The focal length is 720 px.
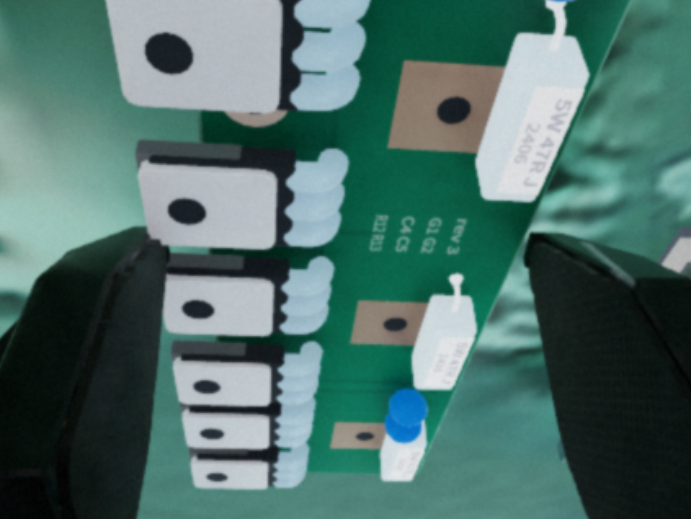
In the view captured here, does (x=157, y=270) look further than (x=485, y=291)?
No

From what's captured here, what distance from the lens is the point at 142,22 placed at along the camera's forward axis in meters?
0.073

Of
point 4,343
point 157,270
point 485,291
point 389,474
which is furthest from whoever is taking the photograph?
point 389,474

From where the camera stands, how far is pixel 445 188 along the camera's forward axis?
0.101 metres

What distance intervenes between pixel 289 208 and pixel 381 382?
5.9 centimetres

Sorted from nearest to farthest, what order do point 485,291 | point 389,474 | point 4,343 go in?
point 4,343 < point 485,291 < point 389,474

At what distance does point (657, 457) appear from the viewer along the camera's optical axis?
0.069m

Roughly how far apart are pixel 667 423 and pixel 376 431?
0.097 metres

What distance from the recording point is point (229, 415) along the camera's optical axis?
13.9 centimetres

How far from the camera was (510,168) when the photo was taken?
0.087 metres

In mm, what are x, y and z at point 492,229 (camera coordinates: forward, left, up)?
(108, -22, 4)

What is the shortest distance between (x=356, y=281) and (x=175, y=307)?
0.029 meters

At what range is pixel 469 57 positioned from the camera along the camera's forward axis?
8.5cm

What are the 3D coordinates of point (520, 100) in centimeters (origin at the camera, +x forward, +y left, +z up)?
(8.0, -1.9, 1.7)

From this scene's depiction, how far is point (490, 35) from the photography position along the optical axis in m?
0.082

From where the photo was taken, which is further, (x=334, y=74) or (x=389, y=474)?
(x=389, y=474)

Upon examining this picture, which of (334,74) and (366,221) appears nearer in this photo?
(334,74)

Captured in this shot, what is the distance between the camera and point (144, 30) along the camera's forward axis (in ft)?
0.241

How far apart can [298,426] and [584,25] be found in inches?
3.72

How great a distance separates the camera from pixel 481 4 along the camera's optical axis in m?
0.079

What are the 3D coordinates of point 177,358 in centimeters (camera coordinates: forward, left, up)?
(12.5, 2.9, -1.7)

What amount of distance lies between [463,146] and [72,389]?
58mm
